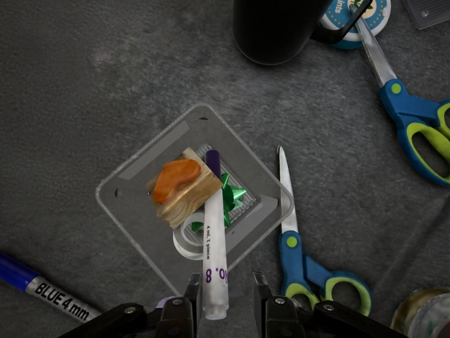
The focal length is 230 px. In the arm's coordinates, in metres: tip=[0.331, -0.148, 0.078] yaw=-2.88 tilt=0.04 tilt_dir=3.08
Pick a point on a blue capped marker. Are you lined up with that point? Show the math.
Blue capped marker: pixel (37, 290)
Going straight down, the gripper lands at: (224, 254)
Error right in the picture ≈ -0.166 m
Error up in the picture ≈ -0.025 m
Picture right, in the arm's axes = (cos(yaw), sin(yaw)) = (cos(-2.88), sin(-2.88)) = (-0.966, -0.259)
Picture up, in the arm's axes = (-sin(yaw), cos(yaw)) = (0.259, -0.966)
Move = error right × picture right + error up × picture up = -0.166 × (-0.966, -0.259) + (-0.025) × (0.259, -0.966) = (0.154, 0.067) m
Goal = tip + move = (0.331, -0.148) + (0.154, 0.067) = (0.485, -0.081) m
Distance to move = √(0.154² + 0.067²) = 0.168 m
Lined up (within 0.02 m)? 0.168 ≥ 0.02, so no
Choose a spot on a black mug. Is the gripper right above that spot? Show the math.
Black mug: pixel (270, 27)
Going straight down, the gripper lands at: (224, 254)
Error right in the picture ≈ 0.035 m
Error up in the picture ≈ 0.190 m
Picture right, in the arm's axes = (cos(yaw), sin(yaw)) = (cos(-2.88), sin(-2.88)) = (-0.966, -0.259)
Picture up, in the arm's axes = (-sin(yaw), cos(yaw)) = (0.259, -0.966)
Move = error right × picture right + error up × picture up = 0.035 × (-0.966, -0.259) + 0.190 × (0.259, -0.966) = (0.015, -0.193) m
Goal = tip + move = (0.331, -0.148) + (0.015, -0.193) = (0.346, -0.341) m
Distance to move = √(0.015² + (-0.193)²) = 0.194 m
Lined up (within 0.02 m)? 0.194 ≥ 0.02, so no
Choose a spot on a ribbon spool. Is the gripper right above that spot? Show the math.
Ribbon spool: pixel (411, 310)
Going straight down, the gripper lands at: (224, 254)
Error right in the picture ≈ 0.175 m
Error up in the picture ≈ -0.050 m
Picture right, in the arm's axes = (cos(yaw), sin(yaw)) = (cos(-2.88), sin(-2.88)) = (-0.966, -0.259)
Picture up, in the arm's axes = (-sin(yaw), cos(yaw)) = (0.259, -0.966)
Move = error right × picture right + error up × picture up = 0.175 × (-0.966, -0.259) + (-0.050) × (0.259, -0.966) = (-0.182, 0.003) m
Goal = tip + move = (0.331, -0.148) + (-0.182, 0.003) = (0.149, -0.145) m
Distance to move = √((-0.182)² + 0.003²) = 0.182 m
Lined up (within 0.02 m)? 0.182 ≥ 0.02, so no
